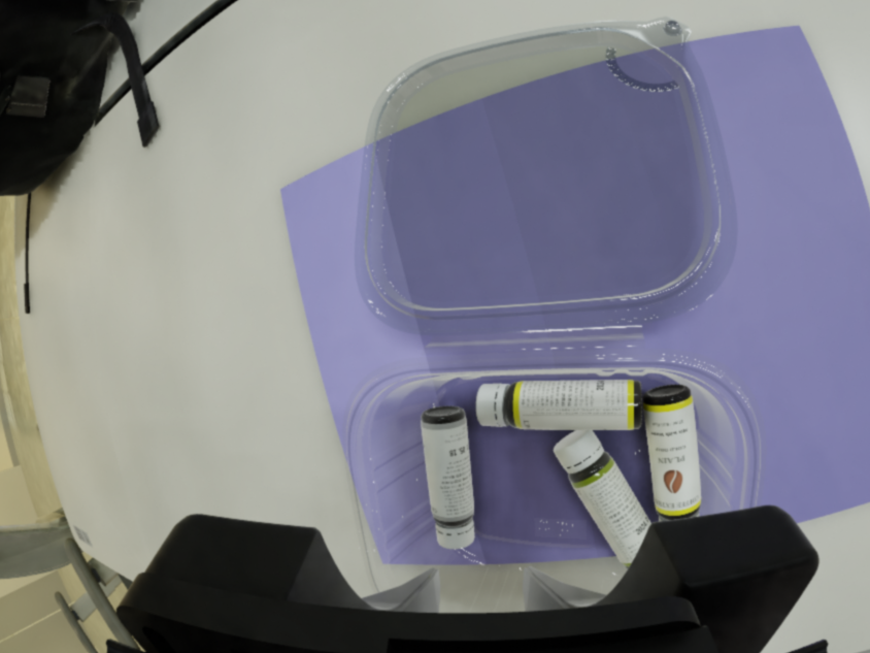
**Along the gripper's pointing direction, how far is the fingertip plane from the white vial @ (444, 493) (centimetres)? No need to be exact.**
8 cm

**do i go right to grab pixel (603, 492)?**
Yes

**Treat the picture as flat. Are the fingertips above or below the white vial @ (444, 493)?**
Below

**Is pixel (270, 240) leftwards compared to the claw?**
Yes

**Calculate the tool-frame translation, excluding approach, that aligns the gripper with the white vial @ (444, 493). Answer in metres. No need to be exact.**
Left by 0.02 m / down by 0.03 m

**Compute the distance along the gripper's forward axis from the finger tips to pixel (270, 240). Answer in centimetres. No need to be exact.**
18 cm

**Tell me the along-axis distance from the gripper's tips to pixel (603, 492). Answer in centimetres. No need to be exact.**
6 cm

